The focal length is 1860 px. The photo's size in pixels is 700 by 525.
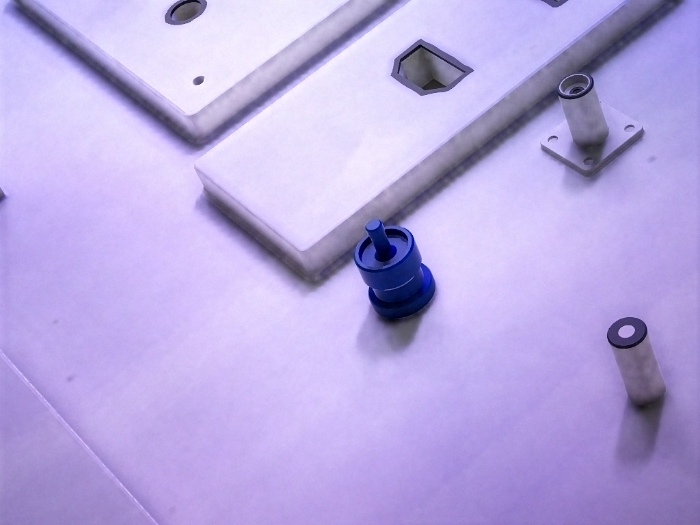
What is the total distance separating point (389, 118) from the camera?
1.419 feet

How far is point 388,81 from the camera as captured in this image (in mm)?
442

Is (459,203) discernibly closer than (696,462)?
No

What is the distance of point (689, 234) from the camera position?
0.39m

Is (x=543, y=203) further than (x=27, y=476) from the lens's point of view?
Yes

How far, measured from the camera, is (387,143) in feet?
1.40

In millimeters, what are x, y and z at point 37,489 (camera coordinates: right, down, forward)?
(-64, 46, 379)

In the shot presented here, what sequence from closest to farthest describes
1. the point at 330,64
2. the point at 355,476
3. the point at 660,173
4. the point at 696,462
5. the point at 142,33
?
the point at 696,462 → the point at 355,476 → the point at 660,173 → the point at 330,64 → the point at 142,33

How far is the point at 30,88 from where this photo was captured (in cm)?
50.6

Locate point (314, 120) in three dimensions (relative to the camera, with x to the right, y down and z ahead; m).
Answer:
(-0.008, -0.034, 0.441)

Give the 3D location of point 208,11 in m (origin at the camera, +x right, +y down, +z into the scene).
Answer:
(-0.037, -0.066, 0.488)

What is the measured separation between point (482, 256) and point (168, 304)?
0.07m

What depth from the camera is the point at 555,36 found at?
433 mm

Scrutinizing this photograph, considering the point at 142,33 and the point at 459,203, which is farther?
the point at 142,33

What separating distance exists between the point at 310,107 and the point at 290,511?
0.375ft

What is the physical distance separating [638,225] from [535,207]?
25 millimetres

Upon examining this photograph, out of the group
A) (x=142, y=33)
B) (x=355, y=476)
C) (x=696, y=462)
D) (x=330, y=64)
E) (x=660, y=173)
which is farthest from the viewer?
(x=142, y=33)

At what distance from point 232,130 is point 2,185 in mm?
64

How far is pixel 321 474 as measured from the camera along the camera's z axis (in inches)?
14.76

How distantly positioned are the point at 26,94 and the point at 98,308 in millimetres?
96

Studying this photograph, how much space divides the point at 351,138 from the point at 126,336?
0.227 ft

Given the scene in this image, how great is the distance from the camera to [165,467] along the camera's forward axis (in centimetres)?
39.1

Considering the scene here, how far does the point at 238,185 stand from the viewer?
1.424 feet
